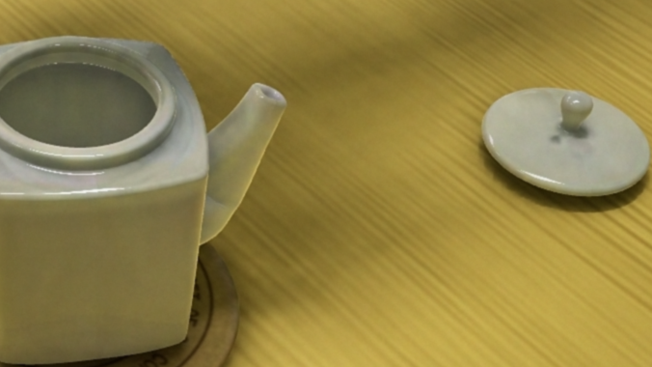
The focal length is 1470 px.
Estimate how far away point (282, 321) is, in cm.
42.0
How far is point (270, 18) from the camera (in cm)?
53.3
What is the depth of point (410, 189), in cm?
46.8
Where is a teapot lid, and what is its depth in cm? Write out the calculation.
Position in the image: (536, 131)
Edges: (482, 131), (649, 152)
Apparent size = √((649 − 482)² + (152 − 131)²) = 168 px
True size ≈ 5.5 cm
Depth = focal length × true size ÷ apparent size = 1470 × 5.5 ÷ 168 = 48.1 cm
